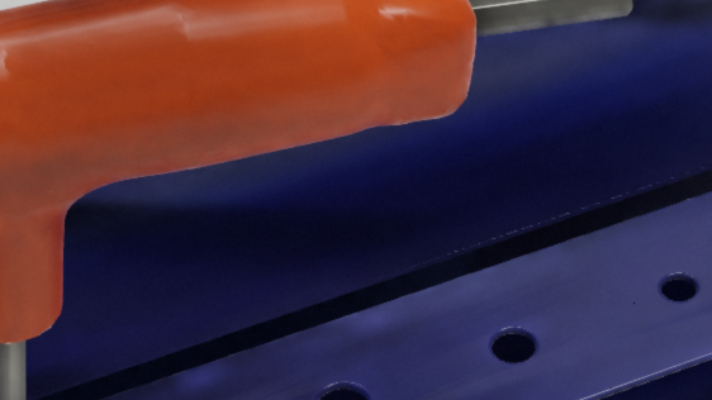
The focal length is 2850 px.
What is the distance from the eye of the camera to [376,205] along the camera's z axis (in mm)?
398

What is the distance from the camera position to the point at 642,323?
33.7 cm

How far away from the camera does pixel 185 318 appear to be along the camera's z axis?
0.398 metres

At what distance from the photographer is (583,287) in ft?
1.119

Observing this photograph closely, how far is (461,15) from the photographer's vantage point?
0.282m

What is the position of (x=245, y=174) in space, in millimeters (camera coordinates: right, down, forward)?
(-15, -3, 383)

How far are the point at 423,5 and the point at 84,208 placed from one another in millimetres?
106

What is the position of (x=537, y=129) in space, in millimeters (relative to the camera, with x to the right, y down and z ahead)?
(26, -10, 401)

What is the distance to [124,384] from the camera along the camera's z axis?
0.438m

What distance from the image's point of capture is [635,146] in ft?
1.352

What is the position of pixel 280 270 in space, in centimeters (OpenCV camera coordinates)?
(-1.1, 1.0, 40.0)

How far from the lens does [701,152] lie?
0.419 m

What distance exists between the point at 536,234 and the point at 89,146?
7.49 inches

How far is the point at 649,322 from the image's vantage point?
0.337m
